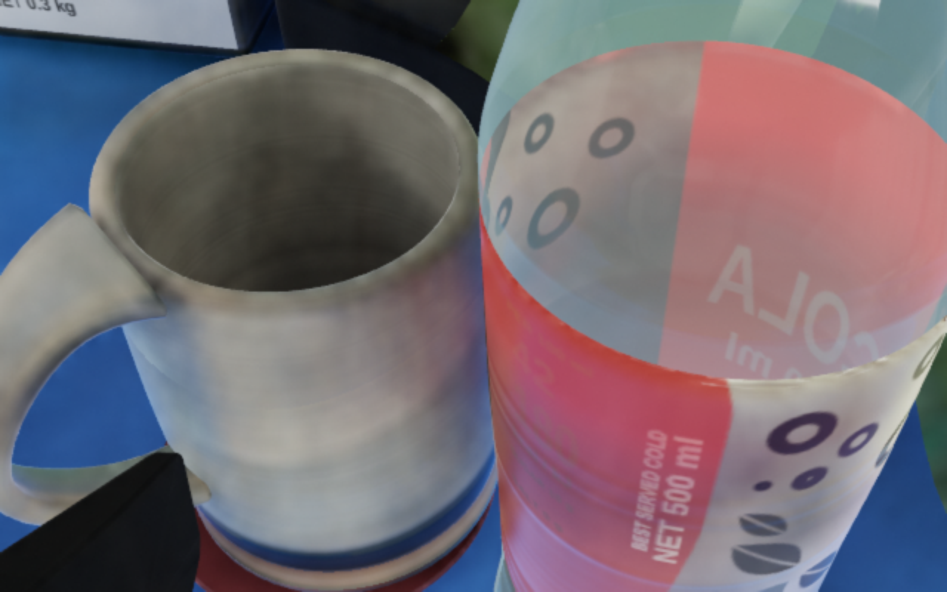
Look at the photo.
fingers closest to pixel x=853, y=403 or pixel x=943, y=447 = Pixel x=853, y=403
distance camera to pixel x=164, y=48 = 16.0 inches
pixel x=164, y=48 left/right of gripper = Left
